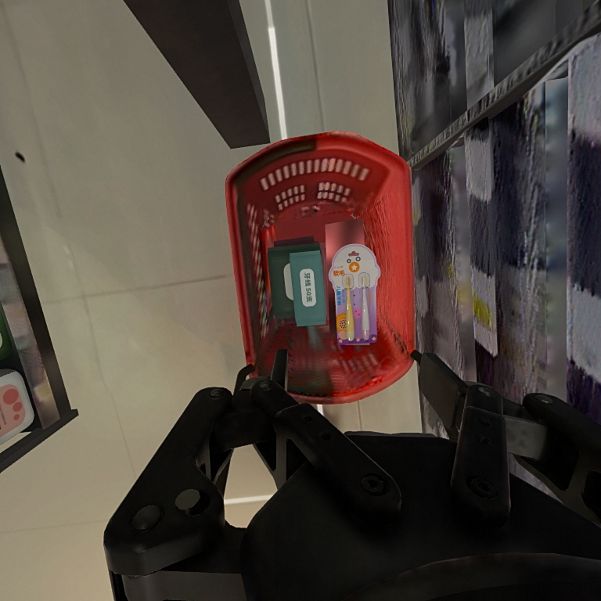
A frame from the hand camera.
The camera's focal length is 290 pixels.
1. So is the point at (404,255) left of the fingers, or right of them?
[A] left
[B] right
B
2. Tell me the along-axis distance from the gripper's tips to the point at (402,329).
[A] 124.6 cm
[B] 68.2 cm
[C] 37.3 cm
C
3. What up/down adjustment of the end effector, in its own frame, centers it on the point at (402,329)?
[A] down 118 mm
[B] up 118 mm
A
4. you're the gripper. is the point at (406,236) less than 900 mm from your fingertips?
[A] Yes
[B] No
A
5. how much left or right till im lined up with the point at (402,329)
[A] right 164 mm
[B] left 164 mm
A
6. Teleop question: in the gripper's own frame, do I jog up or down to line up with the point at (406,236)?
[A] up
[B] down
A
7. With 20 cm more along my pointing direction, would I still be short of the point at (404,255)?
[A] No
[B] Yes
B
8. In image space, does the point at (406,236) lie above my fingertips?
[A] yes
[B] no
A
